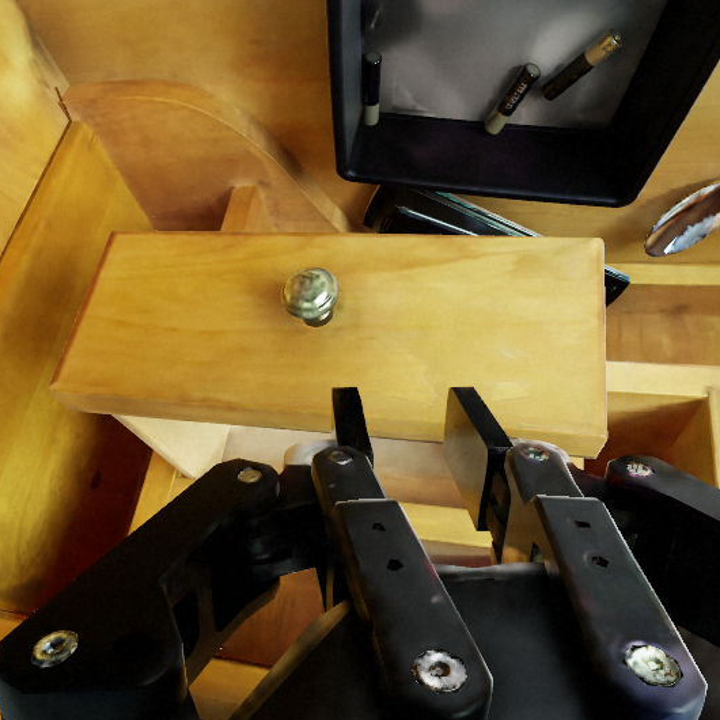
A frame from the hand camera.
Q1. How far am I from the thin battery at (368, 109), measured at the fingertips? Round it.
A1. Around 0.26 m

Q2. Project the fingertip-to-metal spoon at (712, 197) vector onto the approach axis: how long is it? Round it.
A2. Around 0.25 m

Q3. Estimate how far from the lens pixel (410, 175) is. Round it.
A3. Around 0.37 m

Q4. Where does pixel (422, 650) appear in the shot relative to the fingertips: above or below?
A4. Below

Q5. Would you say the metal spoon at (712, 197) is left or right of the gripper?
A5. Right

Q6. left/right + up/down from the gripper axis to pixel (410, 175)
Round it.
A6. 0.04 m right, 0.05 m up

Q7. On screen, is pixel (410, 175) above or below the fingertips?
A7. Above

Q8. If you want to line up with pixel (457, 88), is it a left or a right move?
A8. Right

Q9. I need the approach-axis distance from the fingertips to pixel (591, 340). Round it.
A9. Around 0.04 m

